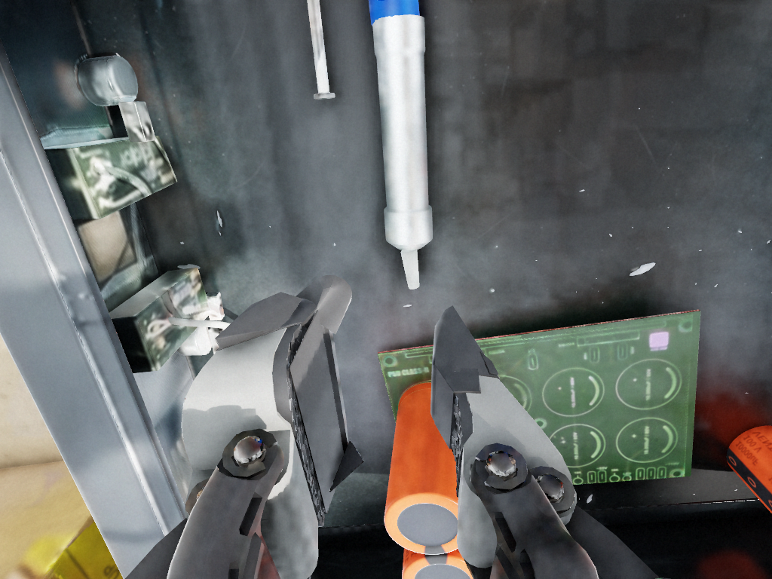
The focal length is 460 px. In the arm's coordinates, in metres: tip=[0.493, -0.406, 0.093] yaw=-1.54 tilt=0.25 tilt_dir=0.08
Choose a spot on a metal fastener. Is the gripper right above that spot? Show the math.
Metal fastener: at (314, 30)
Spot straight below the gripper: (392, 240)
Offset right in the image ≈ -0.025 m
Offset up in the image ≈ 0.087 m
Image right, in the arm's axes = (cos(yaw), sin(yaw)) = (cos(-1.54), sin(-1.54)) = (0.031, -1.000)
Image up, in the arm's axes = (-sin(yaw), cos(yaw)) = (1.000, 0.031)
Move = offset right * image right + offset up * image up = -0.025 * (0.031, -1.000) + 0.087 * (1.000, 0.031) = (0.086, 0.028) m
Target = tip + move = (0.493, -0.406) + (0.086, 0.028) = (0.579, -0.378) m
Length of the move = sqrt(0.086^2 + 0.028^2) = 0.090 m
Lined up (within 0.02 m)? 0.090 >= 0.02, so no
